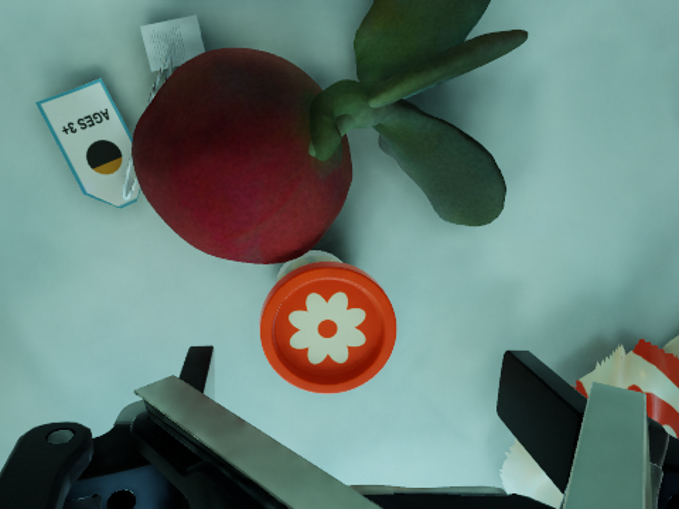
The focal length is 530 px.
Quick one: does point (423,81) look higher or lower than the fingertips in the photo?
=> Higher
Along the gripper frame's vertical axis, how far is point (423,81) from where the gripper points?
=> Up by 86 millimetres
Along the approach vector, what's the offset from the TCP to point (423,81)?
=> 22 millimetres
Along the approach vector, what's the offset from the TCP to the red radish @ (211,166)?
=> 15 millimetres
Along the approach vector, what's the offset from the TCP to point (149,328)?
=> 85 millimetres
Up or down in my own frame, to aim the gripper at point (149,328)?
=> Down
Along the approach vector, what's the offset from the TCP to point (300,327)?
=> 32 millimetres
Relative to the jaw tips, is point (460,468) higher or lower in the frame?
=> Lower
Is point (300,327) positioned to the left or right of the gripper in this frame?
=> Left
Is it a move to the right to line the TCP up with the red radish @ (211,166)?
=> No
